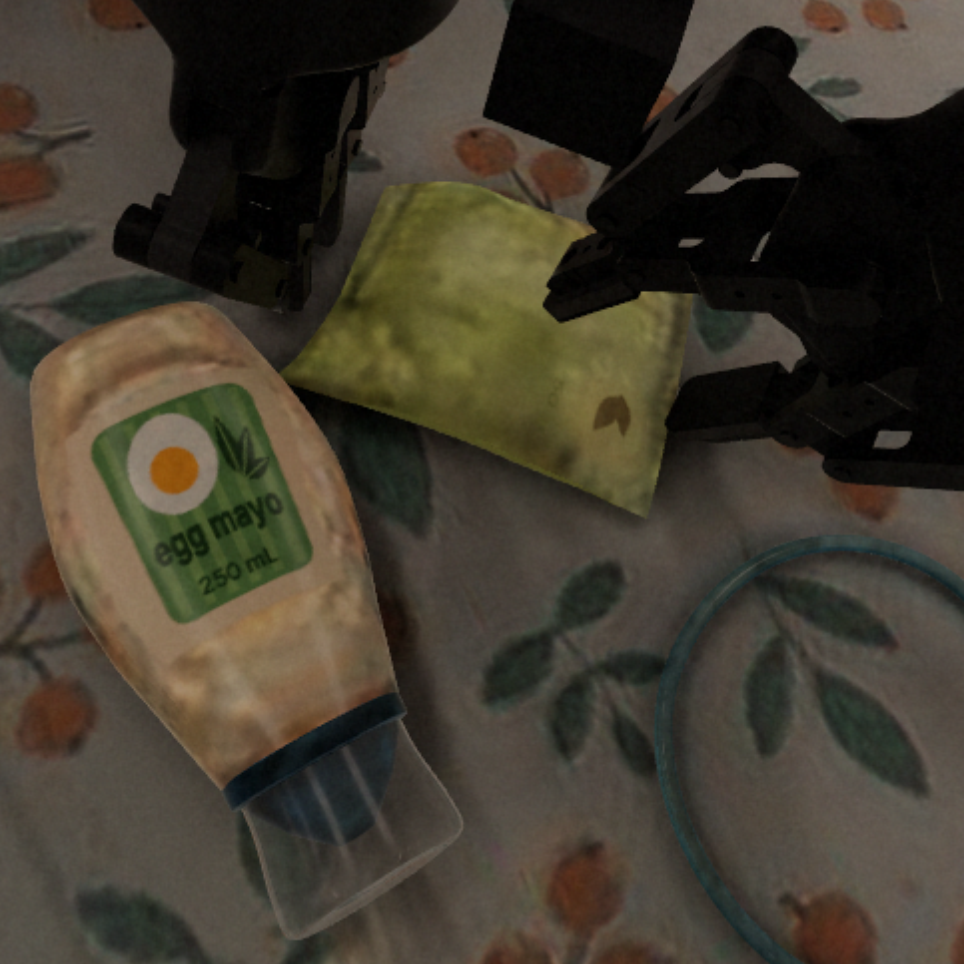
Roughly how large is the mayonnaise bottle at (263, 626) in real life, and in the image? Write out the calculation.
Actual size ≈ 15.3 cm
Edge pixels: (86, 331), (411, 873)
Size in the image = √((411 - 86)² + (873 - 331)²) = 632 px
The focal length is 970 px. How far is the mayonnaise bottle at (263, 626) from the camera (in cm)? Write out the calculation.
Depth = focal length · actual size / size in the image = 970 · 15.3 / 632 = 23.5 cm
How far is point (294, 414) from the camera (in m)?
0.259
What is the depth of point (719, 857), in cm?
26.9
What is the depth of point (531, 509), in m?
0.299
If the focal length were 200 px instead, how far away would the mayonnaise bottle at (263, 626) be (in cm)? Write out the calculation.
Depth = focal length · actual size / size in the image = 200 · 15.3 / 632 = 4.8 cm
